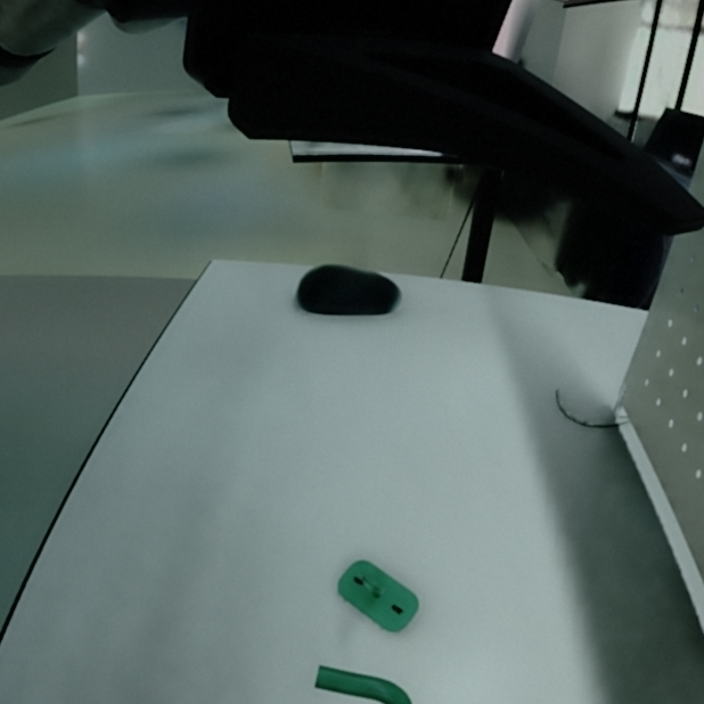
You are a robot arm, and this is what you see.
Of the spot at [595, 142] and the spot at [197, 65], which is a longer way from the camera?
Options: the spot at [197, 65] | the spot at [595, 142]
the spot at [197, 65]
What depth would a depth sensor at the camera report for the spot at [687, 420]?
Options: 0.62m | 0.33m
0.33m
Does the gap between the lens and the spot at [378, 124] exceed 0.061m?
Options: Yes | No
Yes
